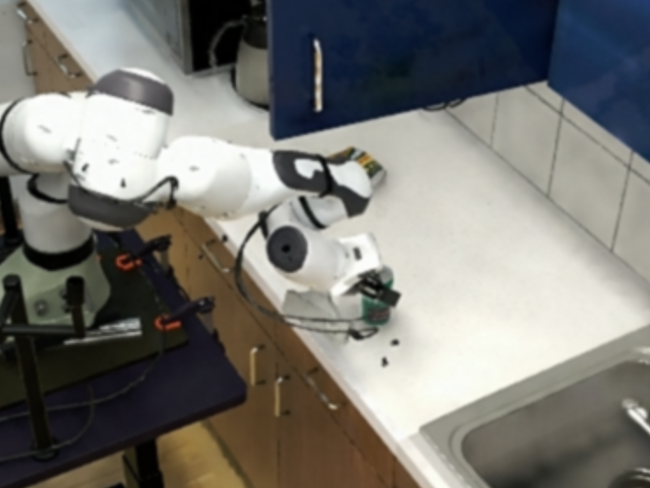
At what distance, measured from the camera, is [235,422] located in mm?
2892

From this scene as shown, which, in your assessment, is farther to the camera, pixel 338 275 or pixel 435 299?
pixel 435 299

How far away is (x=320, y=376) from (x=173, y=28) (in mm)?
949

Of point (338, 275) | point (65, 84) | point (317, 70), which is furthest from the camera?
point (65, 84)

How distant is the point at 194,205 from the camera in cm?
167.7

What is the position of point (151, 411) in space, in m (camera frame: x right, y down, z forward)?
(-0.282, 0.272, 2.018)

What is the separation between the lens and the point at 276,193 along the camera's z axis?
5.816 ft

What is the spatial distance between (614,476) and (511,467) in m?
0.181

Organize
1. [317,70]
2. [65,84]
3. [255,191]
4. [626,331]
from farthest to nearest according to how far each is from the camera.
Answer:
[65,84], [626,331], [255,191], [317,70]

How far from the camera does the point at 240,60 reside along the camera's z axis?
9.025 feet

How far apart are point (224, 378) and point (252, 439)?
0.766 metres

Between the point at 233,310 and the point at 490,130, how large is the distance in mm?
670

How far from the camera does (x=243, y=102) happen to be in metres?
2.786

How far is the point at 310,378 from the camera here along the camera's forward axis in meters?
2.288

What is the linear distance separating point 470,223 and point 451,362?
40.3 centimetres

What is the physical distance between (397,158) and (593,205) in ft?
1.477

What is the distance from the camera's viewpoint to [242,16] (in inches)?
106.89

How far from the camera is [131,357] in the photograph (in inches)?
82.60

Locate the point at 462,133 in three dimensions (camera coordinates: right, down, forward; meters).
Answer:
(0.301, -0.241, 2.710)

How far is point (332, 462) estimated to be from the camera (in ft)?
7.872

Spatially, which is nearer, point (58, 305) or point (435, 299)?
point (58, 305)

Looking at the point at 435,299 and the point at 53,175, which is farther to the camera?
the point at 435,299

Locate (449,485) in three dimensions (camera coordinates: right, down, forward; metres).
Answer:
(0.196, 0.379, 1.940)
